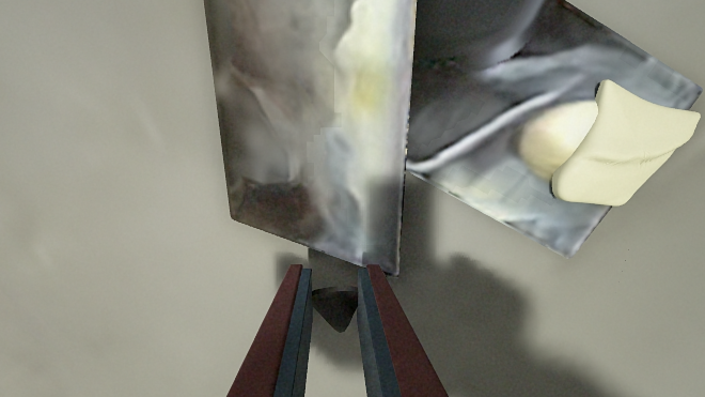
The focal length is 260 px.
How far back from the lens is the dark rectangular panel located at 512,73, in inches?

Roughly 3.8 inches

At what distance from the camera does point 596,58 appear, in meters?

Roughly 0.097 meters

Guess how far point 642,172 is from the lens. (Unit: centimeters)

Roughly 9.8 centimeters

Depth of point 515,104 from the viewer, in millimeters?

Roughly 98 millimeters

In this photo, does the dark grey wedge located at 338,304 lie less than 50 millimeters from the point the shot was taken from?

No

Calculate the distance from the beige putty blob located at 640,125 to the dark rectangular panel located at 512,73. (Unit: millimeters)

Roughly 45 millimeters

